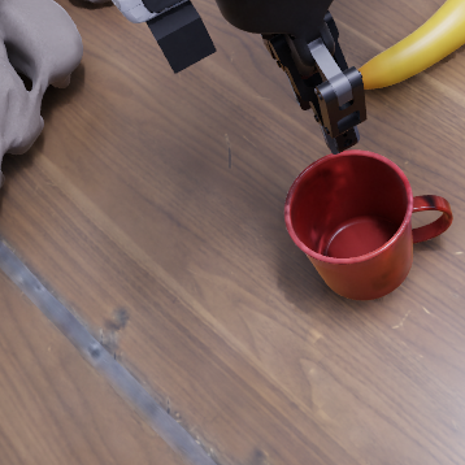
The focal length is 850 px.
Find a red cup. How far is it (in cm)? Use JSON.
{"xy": [373, 239], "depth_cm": 67.5}
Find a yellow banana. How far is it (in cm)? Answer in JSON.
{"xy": [394, 66], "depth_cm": 72.3}
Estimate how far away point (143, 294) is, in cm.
70.4
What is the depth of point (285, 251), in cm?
69.2
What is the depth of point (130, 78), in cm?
82.6
